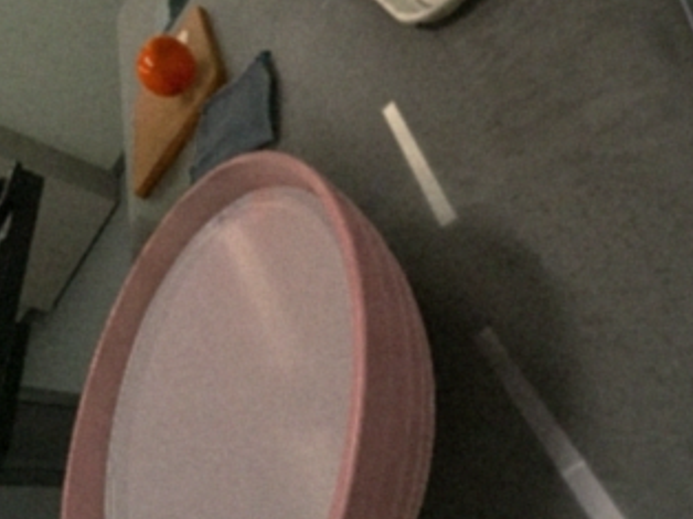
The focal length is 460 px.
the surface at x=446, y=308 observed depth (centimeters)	23.0
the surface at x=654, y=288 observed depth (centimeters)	17.5
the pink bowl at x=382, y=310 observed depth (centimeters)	14.8
